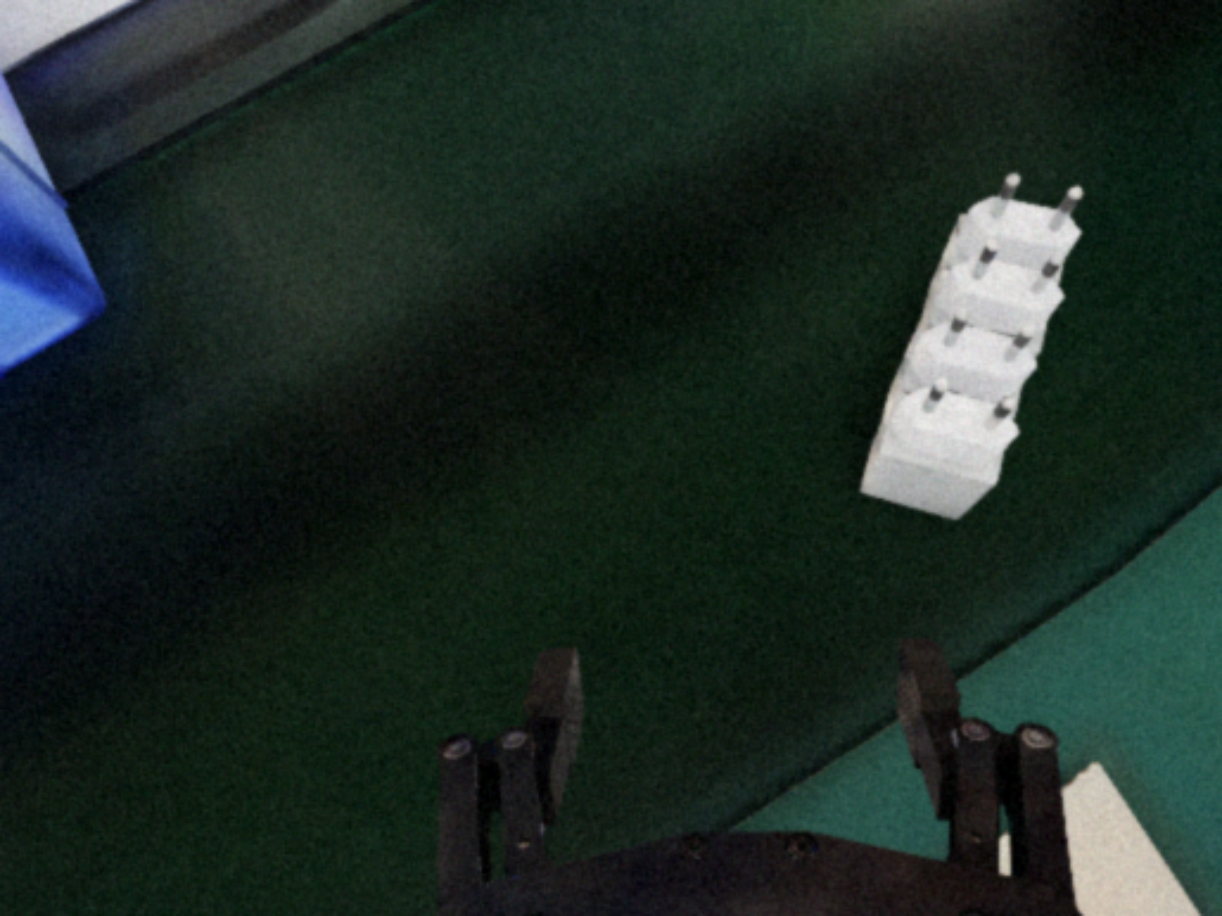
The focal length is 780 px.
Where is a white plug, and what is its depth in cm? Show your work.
Position in the image: (917, 456)
Edges: (878, 428), (1001, 463)
Span in pixels = √((1001 - 878)² + (463 - 428)²) = 128 px
Actual span ≈ 4.2 cm
Depth = focal length × actual span / span in pixels = 780 × 4.2 / 128 = 25.6 cm
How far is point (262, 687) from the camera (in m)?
0.291
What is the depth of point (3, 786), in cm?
28.7
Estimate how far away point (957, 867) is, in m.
0.113
